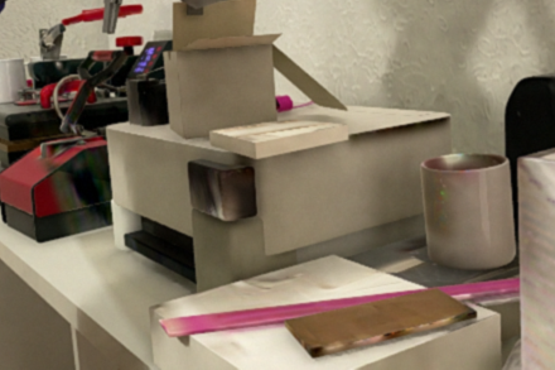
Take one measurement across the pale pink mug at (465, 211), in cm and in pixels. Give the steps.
Real size ≈ 8.0 cm
Edges: (425, 215), (513, 208)
Size in the image = √((513 - 425)² + (215 - 208)²) = 88 px
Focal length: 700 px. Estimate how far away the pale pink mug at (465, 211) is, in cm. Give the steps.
Distance = focal length × real size / size in the image = 700 × 8.0 / 88 = 63.6 cm
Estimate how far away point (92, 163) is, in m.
1.075
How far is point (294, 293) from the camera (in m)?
0.623
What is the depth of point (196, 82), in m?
0.776
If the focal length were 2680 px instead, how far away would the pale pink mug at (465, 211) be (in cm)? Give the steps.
Distance = focal length × real size / size in the image = 2680 × 8.0 / 88 = 243.6 cm
